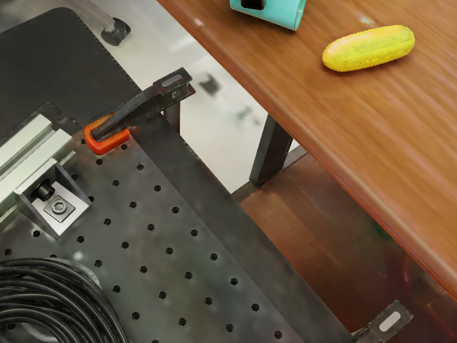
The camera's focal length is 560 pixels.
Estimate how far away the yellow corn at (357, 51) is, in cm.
51.9
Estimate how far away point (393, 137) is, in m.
0.484
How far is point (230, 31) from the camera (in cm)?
53.8
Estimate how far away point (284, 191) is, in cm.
123.2
